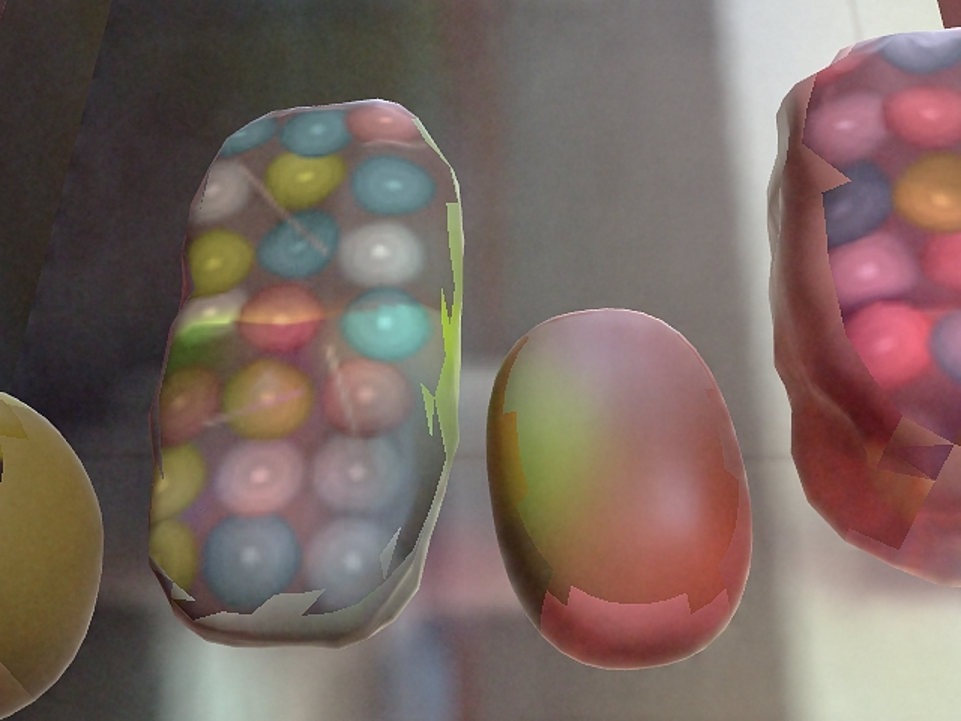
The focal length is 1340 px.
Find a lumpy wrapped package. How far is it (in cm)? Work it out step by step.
Position in the image: (337, 299)
Endpoints: (160, 370), (459, 377)
Size in the image = √((459 - 160)² + (377 - 370)²) = 299 px
Physical size ≈ 4.9 cm
Depth = focal length × physical size / size in the image = 1340 × 4.9 / 299 = 22.0 cm
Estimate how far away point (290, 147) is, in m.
0.245
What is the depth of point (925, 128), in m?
0.208
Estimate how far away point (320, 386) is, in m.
0.214
